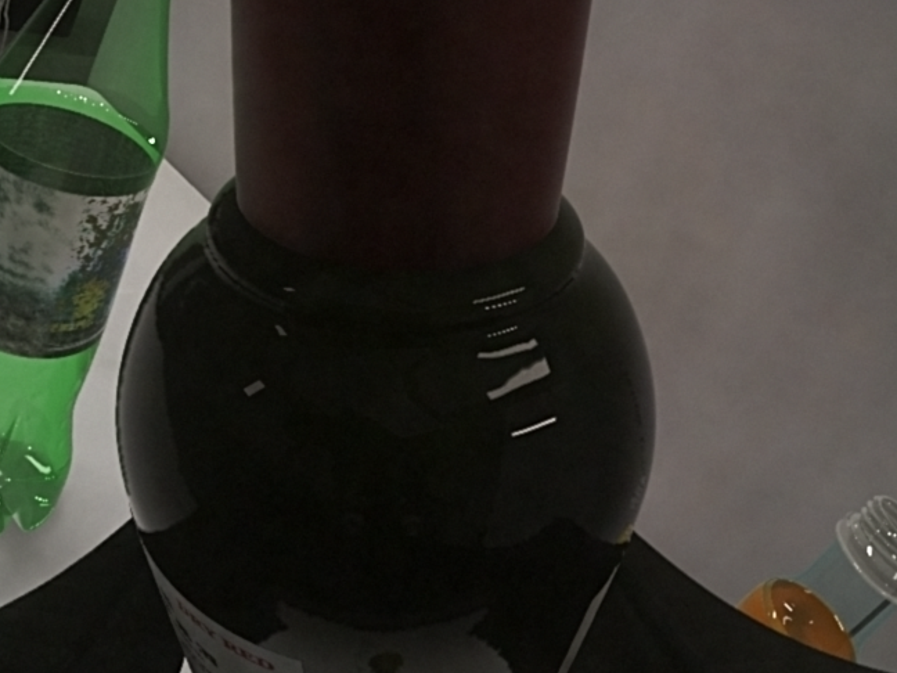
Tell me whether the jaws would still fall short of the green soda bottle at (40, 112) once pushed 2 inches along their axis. yep
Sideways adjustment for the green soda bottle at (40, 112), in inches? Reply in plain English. Roughly 3.5 inches to the left for the green soda bottle at (40, 112).
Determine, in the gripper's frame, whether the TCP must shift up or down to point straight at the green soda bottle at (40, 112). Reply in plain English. In the gripper's own frame, the vertical direction toward the green soda bottle at (40, 112) is up.
